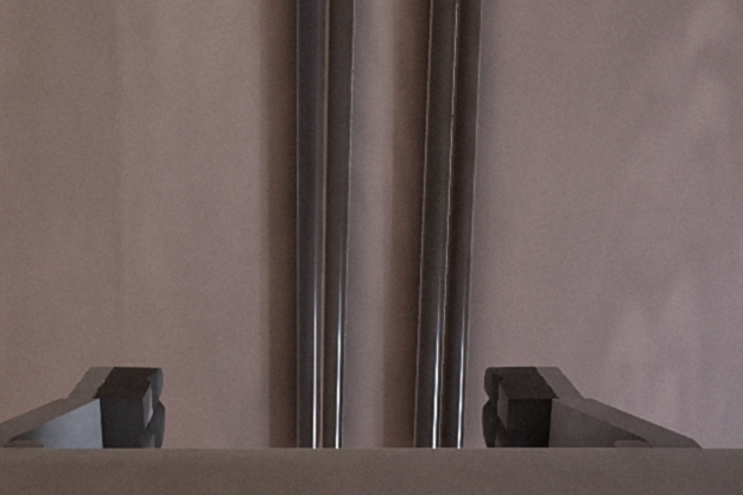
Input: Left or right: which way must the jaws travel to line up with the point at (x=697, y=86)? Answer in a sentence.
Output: To bring the tool in line with the point at (x=697, y=86), nudge it right.
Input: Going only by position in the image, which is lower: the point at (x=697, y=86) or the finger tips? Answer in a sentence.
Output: In the image, the finger tips appear lower than the point at (x=697, y=86).
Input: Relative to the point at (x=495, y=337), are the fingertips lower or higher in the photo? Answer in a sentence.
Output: In the photo, the fingertips appear lower than the point at (x=495, y=337).
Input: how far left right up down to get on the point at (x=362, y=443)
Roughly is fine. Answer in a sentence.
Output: In its own frame, the gripper should go toward the point at (x=362, y=443) by 2 cm to the right and 8 cm down.
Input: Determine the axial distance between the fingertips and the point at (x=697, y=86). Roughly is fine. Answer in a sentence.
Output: The approach-axis offset between the TCP and the point at (x=697, y=86) is 13 cm.
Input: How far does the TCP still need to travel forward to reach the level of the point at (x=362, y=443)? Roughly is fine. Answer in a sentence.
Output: For the fingertips to be even with the point at (x=362, y=443), the arm must advance 12 cm.
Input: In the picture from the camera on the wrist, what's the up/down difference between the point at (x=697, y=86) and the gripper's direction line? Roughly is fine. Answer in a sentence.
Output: In gripper coordinates, the vertical delta from the gripper's pointing axis to the point at (x=697, y=86) is 6 cm up.
